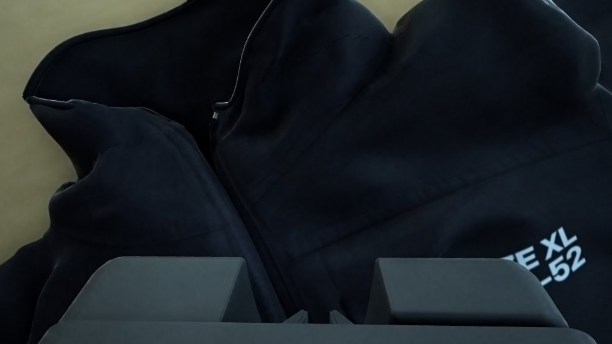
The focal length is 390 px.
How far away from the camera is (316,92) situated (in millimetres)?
168

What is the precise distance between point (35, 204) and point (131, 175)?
8.2cm

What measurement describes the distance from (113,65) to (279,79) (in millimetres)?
91

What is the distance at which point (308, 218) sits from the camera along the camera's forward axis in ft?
0.59

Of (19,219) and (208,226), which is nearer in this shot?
(208,226)

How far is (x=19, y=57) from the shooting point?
223mm

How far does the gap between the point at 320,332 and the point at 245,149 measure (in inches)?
5.71

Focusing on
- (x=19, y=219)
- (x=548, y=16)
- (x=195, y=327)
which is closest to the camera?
(x=195, y=327)

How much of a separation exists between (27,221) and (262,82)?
0.15 meters

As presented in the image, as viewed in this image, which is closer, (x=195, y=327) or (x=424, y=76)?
(x=195, y=327)

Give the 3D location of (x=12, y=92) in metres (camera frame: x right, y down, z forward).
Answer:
(-0.165, -0.045, 0.218)

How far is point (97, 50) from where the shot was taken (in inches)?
7.54

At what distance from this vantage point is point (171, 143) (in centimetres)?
17.6

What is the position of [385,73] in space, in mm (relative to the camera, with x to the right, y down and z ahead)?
(36, -45, 177)

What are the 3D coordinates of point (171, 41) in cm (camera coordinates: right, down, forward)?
(-7.5, -7.3, 21.7)

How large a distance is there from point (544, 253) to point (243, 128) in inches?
5.98

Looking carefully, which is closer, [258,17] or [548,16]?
[548,16]

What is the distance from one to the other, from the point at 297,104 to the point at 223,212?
2.29 inches

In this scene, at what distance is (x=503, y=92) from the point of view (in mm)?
171

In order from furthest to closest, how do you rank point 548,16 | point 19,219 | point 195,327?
point 19,219 > point 548,16 > point 195,327

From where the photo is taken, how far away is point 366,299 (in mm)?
171

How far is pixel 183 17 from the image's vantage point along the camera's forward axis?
0.23m

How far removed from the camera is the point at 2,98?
0.22 meters
